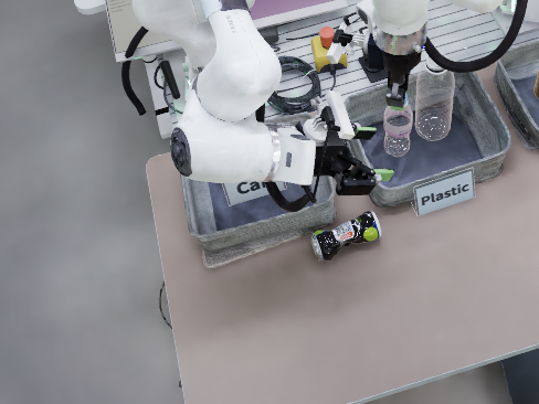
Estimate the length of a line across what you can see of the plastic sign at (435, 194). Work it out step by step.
Real span ~ 13.1 cm
Edge pixels: (410, 203), (474, 181)
Span in pixels = sqrt((474 - 410)**2 + (203 - 181)**2) = 68 px
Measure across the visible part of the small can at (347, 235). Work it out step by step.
Real span ~ 13.3 cm
Edge pixels: (313, 249), (378, 223)
Span in pixels = sqrt((378 - 313)**2 + (249 - 223)**2) = 70 px
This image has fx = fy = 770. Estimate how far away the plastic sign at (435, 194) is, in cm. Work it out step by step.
Distance = focal length * real span / span in pixels = 770 * 13.1 / 68 = 148.3 cm
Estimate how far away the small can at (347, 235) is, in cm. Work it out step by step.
Distance = focal length * real span / span in pixels = 770 * 13.3 / 70 = 146.3 cm
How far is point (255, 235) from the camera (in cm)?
146.7
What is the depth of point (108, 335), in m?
2.31
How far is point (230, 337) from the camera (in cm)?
139.0
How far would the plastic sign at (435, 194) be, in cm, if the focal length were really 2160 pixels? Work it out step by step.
Distance = focal length * real span / span in pixels = 2160 * 13.1 / 68 = 416.1 cm
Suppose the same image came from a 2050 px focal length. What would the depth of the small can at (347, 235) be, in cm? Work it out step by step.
Distance = focal length * real span / span in pixels = 2050 * 13.3 / 70 = 389.5 cm
